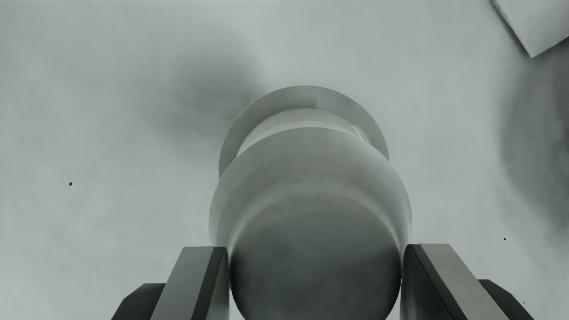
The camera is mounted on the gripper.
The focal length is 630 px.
Question: Which of the two, the point at <34, 289> or the point at <383, 221>, is further from the camera? Tell me briefly.
Answer: The point at <34, 289>.

Question: Tell me the distance between the point at <532, 138> and the point at <225, 267>. Tell me briefly.
Answer: About 15.9 centimetres, straight-line.

Question: Who is nearer to the camera, the point at <528, 39> or the point at <225, 267>? Tell me briefly.
Answer: The point at <225, 267>, by the look of it.

